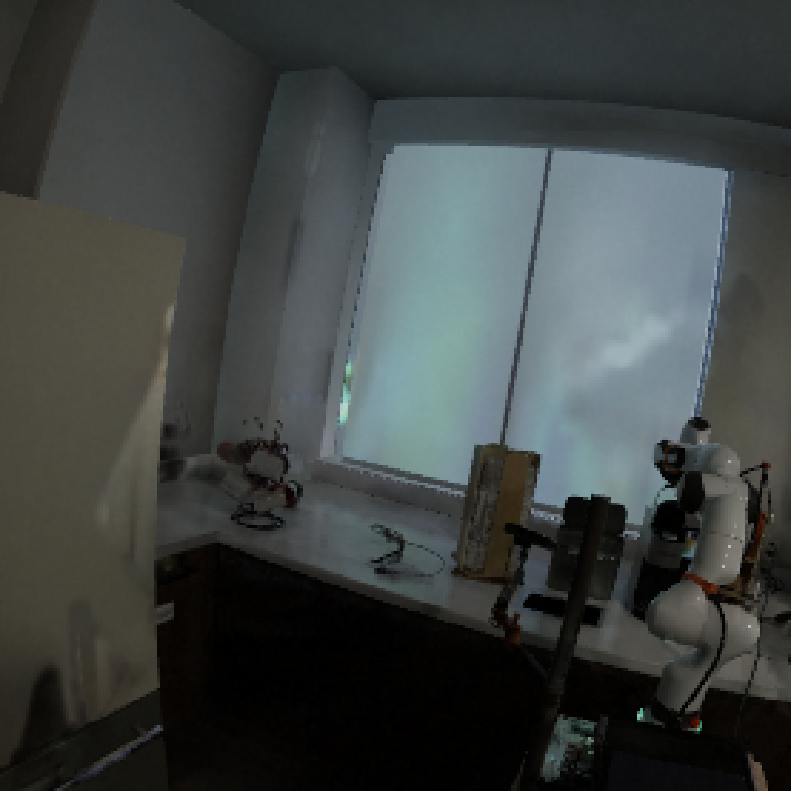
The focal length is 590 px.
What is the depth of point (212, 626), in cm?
211.1
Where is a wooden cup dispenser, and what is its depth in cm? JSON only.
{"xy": [512, 492], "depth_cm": 200.2}
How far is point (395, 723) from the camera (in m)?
1.866
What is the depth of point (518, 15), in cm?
184.5
